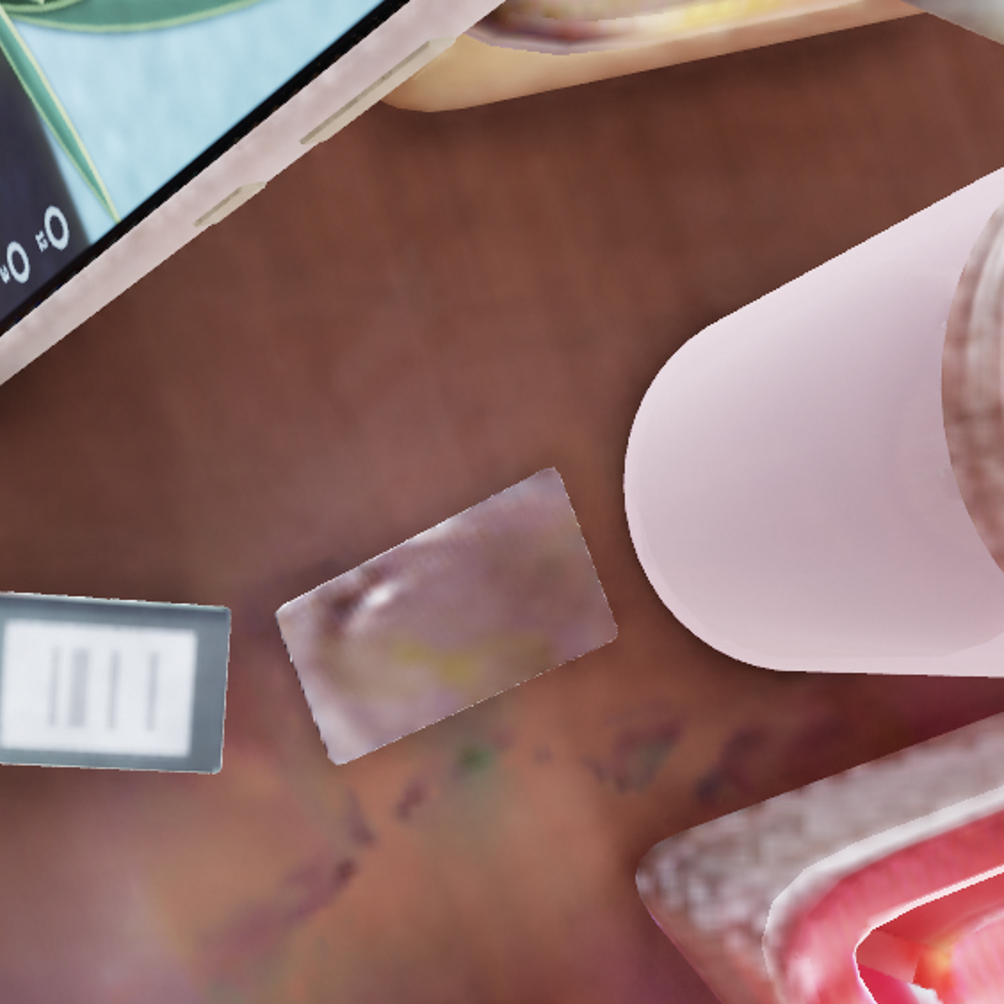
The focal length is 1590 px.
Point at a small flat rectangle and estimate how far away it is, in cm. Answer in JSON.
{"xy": [437, 588], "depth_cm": 26.8}
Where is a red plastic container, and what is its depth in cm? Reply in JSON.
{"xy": [734, 919], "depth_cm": 20.3}
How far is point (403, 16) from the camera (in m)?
0.14
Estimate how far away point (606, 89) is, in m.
0.28
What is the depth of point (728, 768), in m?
0.28
